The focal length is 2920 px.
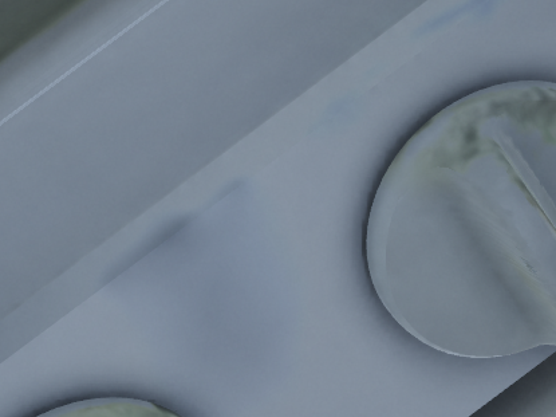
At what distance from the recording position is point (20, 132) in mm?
486

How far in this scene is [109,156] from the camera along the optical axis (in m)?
0.495

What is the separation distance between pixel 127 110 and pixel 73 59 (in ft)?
0.047

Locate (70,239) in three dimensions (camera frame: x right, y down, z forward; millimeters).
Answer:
(-36, 5, 500)

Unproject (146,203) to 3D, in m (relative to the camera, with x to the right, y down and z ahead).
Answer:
(-0.023, -0.001, 0.502)

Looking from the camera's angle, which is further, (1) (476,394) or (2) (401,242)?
(1) (476,394)

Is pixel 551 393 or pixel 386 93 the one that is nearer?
pixel 386 93

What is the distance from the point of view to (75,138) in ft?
1.610

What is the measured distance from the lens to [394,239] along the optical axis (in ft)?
1.664

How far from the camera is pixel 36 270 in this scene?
50.0 cm

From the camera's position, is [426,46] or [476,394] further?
[476,394]

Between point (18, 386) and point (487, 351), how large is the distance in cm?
8.5

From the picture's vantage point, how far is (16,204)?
0.492m

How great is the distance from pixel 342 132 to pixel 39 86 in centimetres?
5.5

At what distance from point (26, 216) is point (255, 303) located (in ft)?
0.149

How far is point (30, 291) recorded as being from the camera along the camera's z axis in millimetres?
502

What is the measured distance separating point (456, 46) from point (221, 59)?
0.042 metres

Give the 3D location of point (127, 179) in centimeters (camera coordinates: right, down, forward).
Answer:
(-2.6, -0.5, 49.9)

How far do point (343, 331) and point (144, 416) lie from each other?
41mm

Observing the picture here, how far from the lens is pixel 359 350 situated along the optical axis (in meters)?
0.525

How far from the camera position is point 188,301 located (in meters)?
0.508
